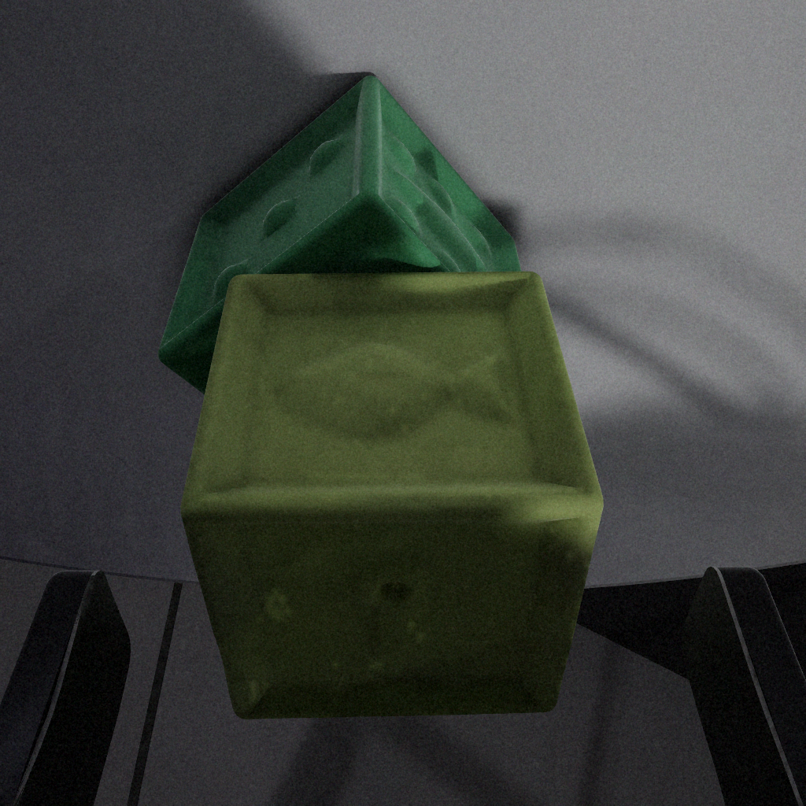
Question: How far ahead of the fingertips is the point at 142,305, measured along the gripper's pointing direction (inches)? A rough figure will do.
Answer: Approx. 4in.

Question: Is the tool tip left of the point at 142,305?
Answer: No.

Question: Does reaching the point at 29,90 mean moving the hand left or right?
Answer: Left.

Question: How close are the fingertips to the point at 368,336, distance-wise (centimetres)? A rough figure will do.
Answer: Approx. 3cm.

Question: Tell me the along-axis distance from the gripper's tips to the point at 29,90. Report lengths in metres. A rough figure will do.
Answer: Approx. 0.09m.

